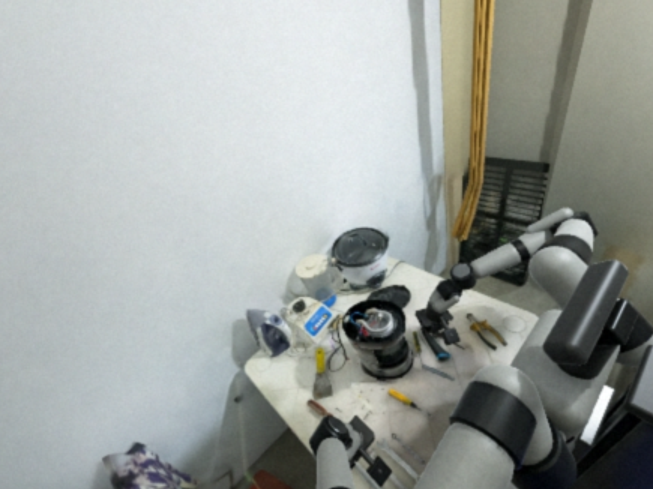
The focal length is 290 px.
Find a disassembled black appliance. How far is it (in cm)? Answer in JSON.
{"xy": [389, 362], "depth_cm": 95.4}
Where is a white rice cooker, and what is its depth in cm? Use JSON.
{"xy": [356, 275], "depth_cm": 123.3}
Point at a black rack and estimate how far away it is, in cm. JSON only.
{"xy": [479, 242], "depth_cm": 209.4}
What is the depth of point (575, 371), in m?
0.431
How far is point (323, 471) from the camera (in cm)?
47.2
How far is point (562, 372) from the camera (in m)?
0.449
